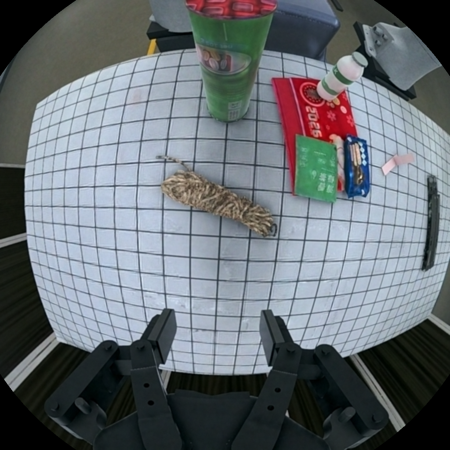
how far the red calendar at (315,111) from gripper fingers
32.6 cm
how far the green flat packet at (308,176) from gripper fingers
24.1 cm
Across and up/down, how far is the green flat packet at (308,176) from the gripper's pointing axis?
13.4 cm to the right and 12.2 cm up
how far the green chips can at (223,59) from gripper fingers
20.7 cm
